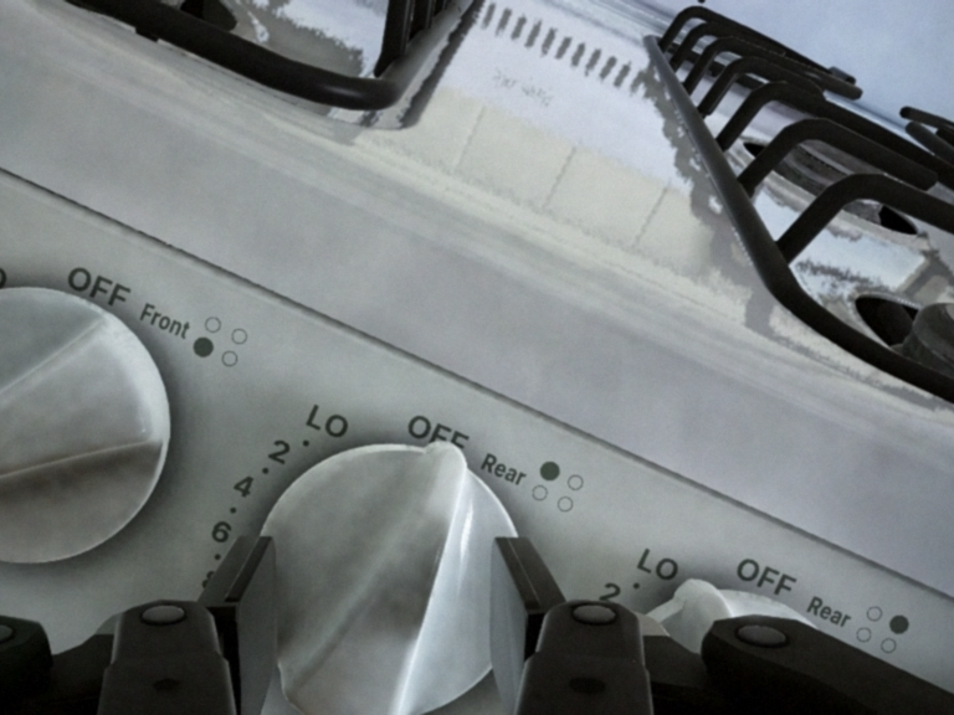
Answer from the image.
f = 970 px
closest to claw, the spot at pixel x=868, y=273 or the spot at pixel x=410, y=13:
The spot at pixel x=410, y=13
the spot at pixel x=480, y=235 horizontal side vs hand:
Right
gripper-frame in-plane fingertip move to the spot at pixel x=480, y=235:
Right: 1.8 centimetres; up: 6.0 centimetres
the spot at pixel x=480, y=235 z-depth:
18.5 centimetres
